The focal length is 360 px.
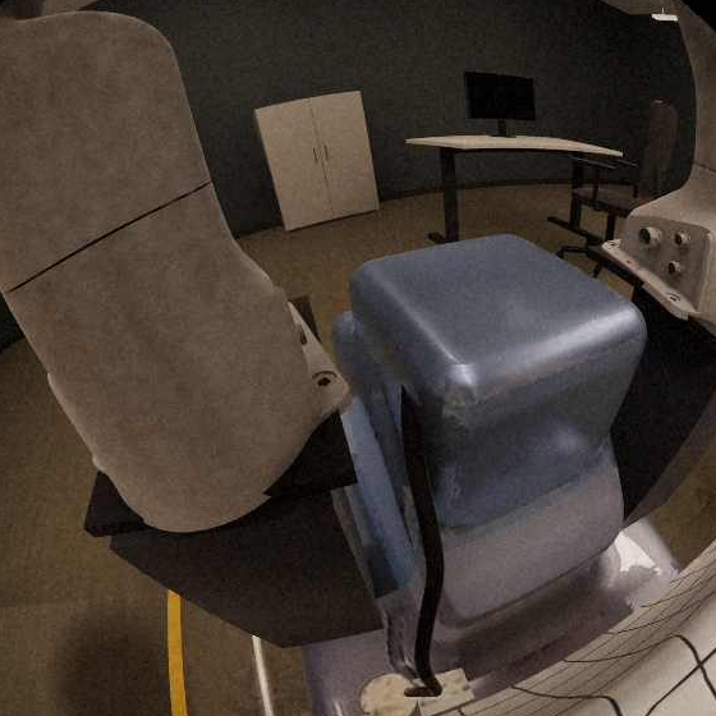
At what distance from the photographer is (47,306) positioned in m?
0.09

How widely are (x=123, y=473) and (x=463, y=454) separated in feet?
0.65

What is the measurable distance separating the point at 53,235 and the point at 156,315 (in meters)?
0.05

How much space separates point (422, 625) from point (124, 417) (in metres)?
0.25

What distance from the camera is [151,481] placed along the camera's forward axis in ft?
0.47

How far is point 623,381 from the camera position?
0.24 metres

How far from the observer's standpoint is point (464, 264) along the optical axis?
29.6cm

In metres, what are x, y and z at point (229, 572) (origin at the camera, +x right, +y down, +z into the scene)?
(-0.083, 0.136, 0.194)

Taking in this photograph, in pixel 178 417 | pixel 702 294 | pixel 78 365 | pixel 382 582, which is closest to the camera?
pixel 78 365

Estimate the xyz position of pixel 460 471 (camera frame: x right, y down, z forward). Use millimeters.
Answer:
(70, 75, 229)

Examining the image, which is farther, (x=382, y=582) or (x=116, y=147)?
(x=382, y=582)

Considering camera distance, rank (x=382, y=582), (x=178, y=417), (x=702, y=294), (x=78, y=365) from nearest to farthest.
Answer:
1. (x=78, y=365)
2. (x=178, y=417)
3. (x=702, y=294)
4. (x=382, y=582)

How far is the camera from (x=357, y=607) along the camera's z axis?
288 mm

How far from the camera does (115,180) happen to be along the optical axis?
0.09 m

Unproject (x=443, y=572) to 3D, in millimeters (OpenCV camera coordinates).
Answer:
(61, 147, 217)

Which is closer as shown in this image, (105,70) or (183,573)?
(105,70)

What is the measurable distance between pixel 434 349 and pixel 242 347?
114 mm

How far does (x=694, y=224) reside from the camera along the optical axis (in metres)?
0.22

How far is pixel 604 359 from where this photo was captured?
0.21 metres

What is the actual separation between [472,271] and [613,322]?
11.9 cm

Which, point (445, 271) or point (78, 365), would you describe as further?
point (445, 271)

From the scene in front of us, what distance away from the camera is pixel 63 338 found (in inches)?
4.02

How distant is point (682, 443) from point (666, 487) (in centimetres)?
14.9
